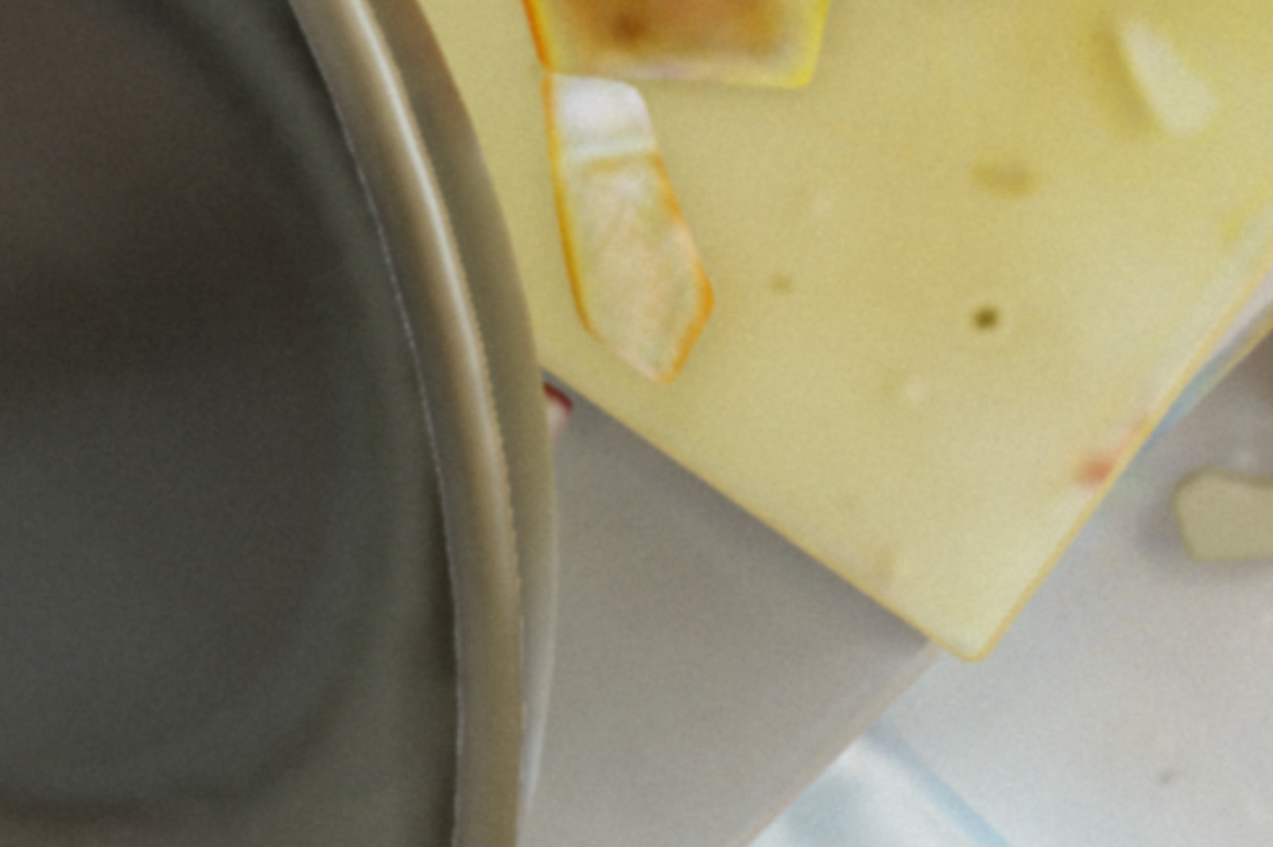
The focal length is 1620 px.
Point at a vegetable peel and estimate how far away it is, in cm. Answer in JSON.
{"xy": [641, 220], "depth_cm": 29.6}
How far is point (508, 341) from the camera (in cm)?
15.5
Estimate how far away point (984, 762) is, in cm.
62.9
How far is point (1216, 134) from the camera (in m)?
0.268
